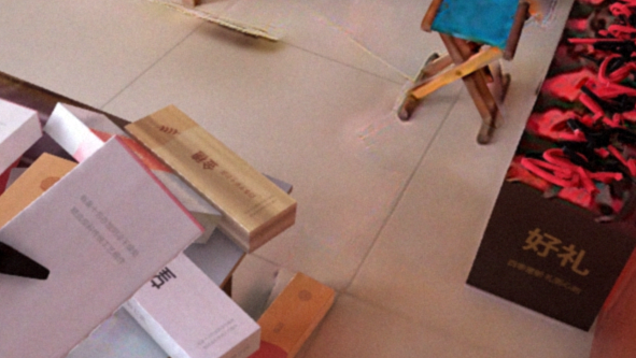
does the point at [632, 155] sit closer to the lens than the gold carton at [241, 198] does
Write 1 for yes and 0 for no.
0
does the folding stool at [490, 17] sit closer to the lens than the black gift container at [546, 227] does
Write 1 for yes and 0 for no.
0
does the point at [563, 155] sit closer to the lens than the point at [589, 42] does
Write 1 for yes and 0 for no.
1
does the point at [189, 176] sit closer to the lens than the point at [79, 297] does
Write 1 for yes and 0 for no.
0
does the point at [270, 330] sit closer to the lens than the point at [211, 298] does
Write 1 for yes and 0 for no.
0
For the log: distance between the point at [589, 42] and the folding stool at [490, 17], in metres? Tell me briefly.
Just about 0.27 m.
